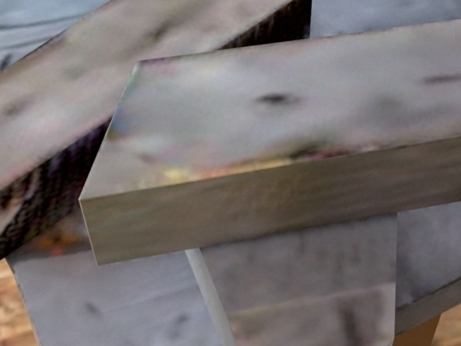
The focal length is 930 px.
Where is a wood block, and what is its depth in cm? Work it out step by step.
Pixel: (412, 133)
Opposite edges: (304, 39), (337, 223)
Apparent span = sqrt((337 - 304)**2 + (223 - 39)**2) = 187 px
True span ~ 6.3 cm
Depth = focal length * true span / apparent span = 930 * 6.3 / 187 = 31.3 cm
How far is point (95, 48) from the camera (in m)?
0.362
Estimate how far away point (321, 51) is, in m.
0.311
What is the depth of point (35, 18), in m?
0.425
